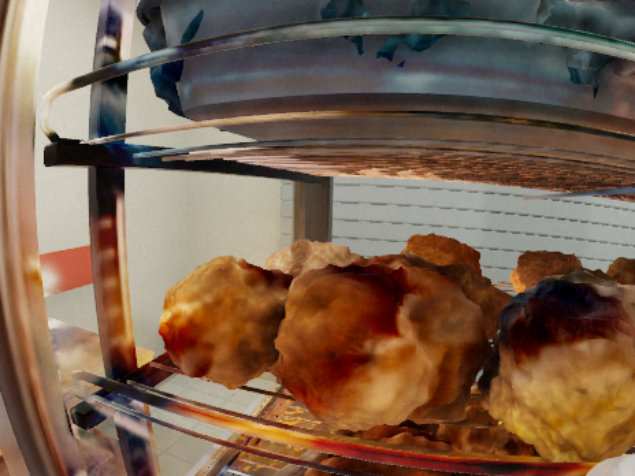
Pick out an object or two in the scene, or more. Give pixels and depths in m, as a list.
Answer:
- fried chicken thigh (403, 313): 0.128 m

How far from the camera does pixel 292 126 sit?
0.149 meters

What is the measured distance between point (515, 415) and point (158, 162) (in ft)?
0.644

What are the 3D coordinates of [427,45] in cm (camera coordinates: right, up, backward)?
(3.1, 5.4, -9.4)

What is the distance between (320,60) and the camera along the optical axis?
0.104 meters

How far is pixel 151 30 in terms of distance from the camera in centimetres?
11.9

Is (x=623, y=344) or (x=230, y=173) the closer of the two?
(x=623, y=344)

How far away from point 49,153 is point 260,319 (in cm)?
11.3

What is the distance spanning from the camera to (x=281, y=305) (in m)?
0.170

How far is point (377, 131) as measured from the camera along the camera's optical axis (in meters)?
0.156

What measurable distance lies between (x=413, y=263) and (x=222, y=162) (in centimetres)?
14.8

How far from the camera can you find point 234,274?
0.177 meters

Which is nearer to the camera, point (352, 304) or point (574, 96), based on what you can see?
point (574, 96)

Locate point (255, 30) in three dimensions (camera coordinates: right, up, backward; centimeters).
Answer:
(-1.5, 5.6, -9.0)

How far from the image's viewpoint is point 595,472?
5.0 centimetres

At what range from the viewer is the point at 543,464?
8.4 cm

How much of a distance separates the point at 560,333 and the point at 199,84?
147mm

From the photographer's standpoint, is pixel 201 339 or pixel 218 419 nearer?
pixel 218 419
